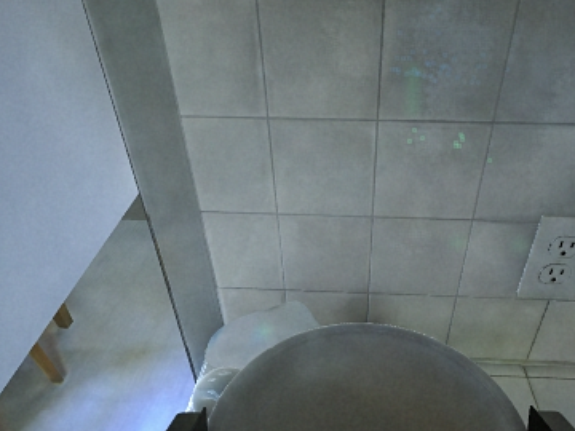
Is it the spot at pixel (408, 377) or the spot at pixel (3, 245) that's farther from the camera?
the spot at pixel (3, 245)
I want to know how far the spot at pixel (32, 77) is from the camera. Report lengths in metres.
0.438 m
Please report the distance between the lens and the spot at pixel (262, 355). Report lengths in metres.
0.135 m
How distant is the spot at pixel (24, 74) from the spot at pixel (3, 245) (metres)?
0.146 m
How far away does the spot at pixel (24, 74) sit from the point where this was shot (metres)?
0.428 m
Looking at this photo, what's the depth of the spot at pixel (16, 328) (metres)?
0.392 m
